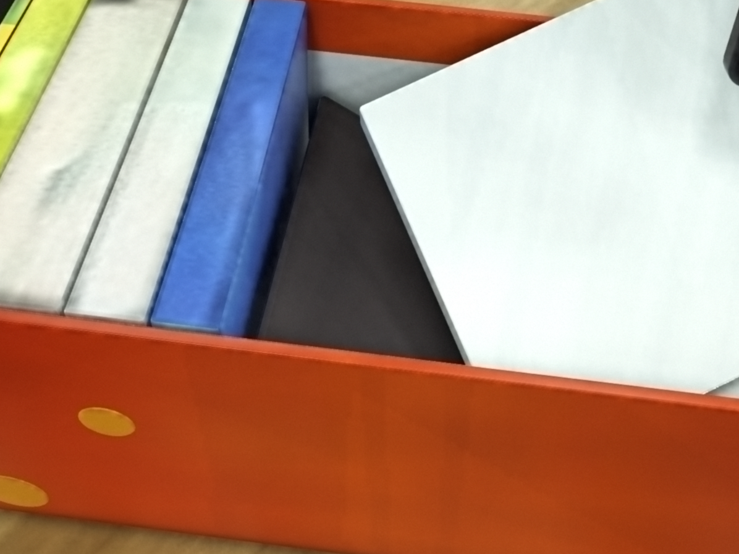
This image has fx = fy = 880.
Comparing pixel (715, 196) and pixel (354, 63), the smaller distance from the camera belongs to pixel (715, 196).
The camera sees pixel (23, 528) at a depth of 9.0 inches.
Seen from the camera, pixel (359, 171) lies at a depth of 9.0 inches.
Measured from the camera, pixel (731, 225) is 7.7 inches away.
